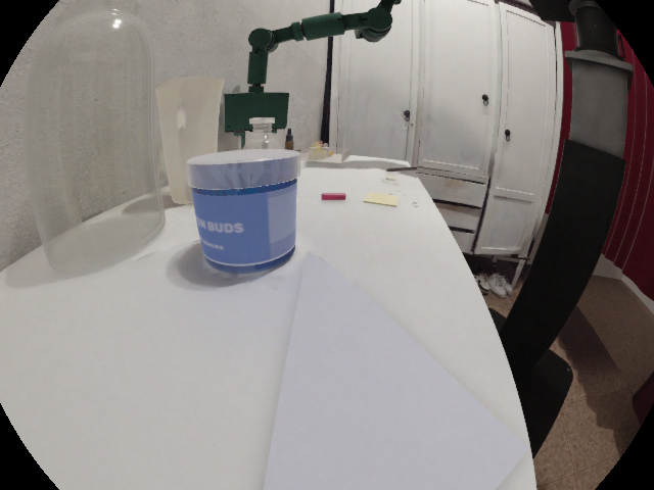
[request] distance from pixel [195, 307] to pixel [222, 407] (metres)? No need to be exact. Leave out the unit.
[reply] 0.07
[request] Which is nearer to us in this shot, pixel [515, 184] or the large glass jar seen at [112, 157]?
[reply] large glass jar seen at [112, 157]
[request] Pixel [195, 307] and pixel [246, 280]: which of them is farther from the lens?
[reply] pixel [246, 280]
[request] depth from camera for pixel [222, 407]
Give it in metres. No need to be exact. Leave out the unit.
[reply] 0.08
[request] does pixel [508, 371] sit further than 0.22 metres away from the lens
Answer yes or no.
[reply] No
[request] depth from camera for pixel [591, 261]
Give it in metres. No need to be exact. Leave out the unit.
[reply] 0.28
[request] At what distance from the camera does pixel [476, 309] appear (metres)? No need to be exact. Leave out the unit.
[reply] 0.13
